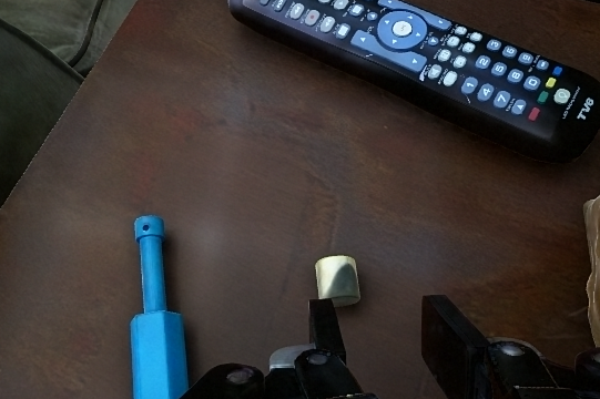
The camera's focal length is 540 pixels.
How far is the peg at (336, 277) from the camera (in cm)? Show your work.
Actual size ≈ 2.3 cm
Endpoints: (333, 256), (340, 305)
Size in pixels = sqrt((340 - 333)^2 + (305 - 256)^2) = 49 px
Distance from the camera = focal length * actual size / size in pixels = 540 * 2.3 / 49 = 25.3 cm
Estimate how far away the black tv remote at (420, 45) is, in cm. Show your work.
Actual size ≈ 4.7 cm
Endpoints: (400, 98), (434, 13)
Size in pixels = sqrt((434 - 400)^2 + (98 - 13)^2) = 92 px
Distance from the camera = focal length * actual size / size in pixels = 540 * 4.7 / 92 = 27.6 cm
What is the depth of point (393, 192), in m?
0.273
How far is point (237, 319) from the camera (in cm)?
25.3
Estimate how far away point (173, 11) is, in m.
0.330
